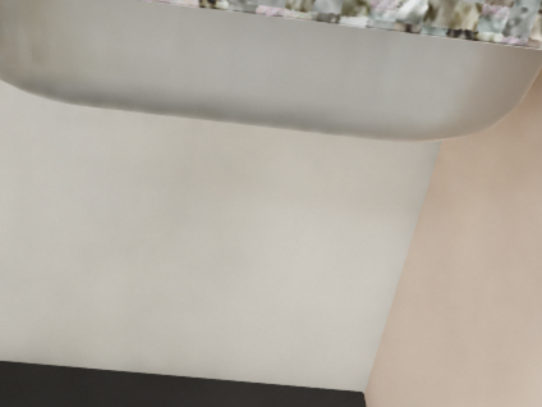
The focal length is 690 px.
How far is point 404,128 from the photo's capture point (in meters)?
0.477

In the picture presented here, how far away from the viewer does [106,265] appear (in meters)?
0.997

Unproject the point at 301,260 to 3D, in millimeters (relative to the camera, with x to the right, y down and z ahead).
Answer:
(43, 83, 1002)

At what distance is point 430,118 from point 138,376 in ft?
2.588

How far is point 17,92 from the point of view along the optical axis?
849 mm

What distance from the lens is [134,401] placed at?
106.1cm

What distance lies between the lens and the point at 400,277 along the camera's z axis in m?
1.017

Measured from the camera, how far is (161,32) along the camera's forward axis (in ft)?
1.393

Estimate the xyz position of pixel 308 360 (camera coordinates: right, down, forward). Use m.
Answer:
(0.060, 0.253, 1.110)

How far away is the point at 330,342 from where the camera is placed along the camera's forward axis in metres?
1.090

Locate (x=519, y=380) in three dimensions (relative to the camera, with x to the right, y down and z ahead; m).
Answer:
(0.224, 0.160, 0.628)

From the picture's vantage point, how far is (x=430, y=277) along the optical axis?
89.2 cm

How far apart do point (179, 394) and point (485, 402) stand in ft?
1.779

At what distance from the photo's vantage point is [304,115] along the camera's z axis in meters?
0.470
